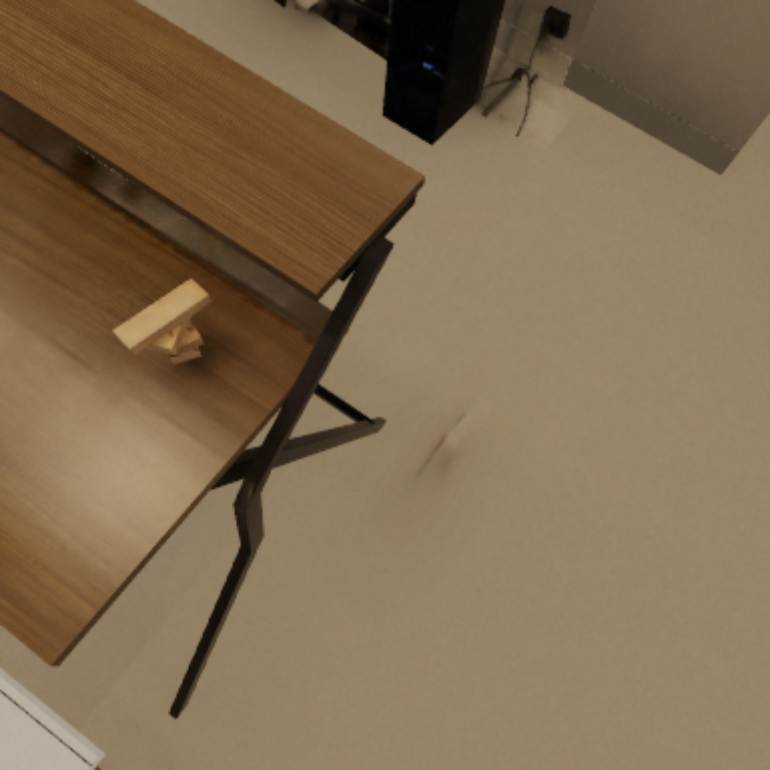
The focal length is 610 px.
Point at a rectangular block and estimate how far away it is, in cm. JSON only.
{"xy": [139, 323], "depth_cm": 62.0}
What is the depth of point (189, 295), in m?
0.641
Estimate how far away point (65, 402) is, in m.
0.666
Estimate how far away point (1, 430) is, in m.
0.645
